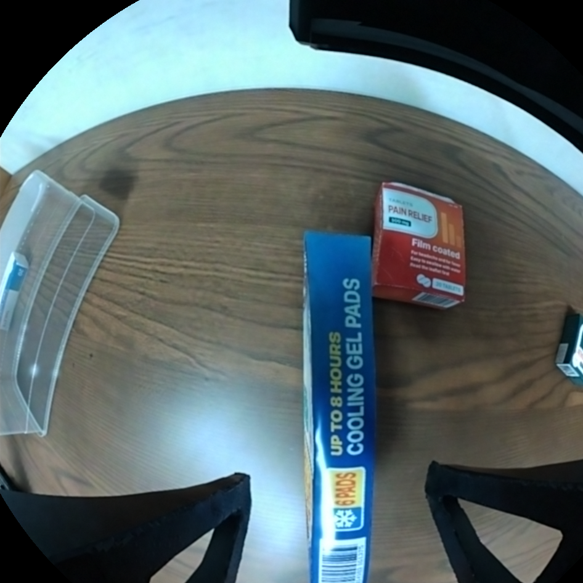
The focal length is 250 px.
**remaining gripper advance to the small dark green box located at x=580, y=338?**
Roughly 81 millimeters.

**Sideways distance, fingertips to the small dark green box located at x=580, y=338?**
279 millimeters to the right.

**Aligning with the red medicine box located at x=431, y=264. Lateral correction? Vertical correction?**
70 millimeters to the right, 100 millimeters up.

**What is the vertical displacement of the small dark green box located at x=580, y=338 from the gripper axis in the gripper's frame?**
41 millimeters up.

